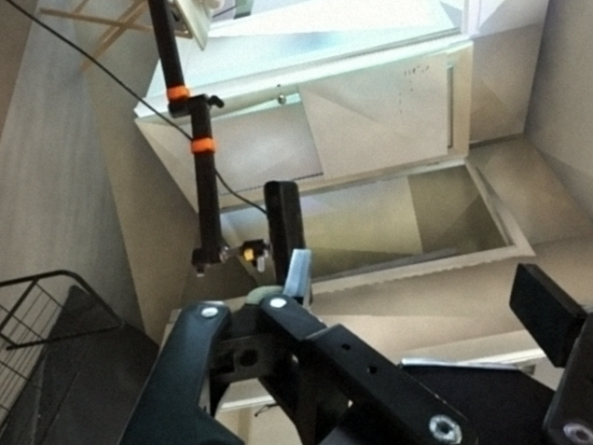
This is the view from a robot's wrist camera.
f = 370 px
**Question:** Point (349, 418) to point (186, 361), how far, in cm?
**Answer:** 3.9

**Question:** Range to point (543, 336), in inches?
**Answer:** 5.0

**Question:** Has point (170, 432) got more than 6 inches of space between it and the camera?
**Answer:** no

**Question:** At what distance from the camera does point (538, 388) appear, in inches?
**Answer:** 3.4

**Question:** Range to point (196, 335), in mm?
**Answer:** 101

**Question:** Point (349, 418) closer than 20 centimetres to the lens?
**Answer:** yes

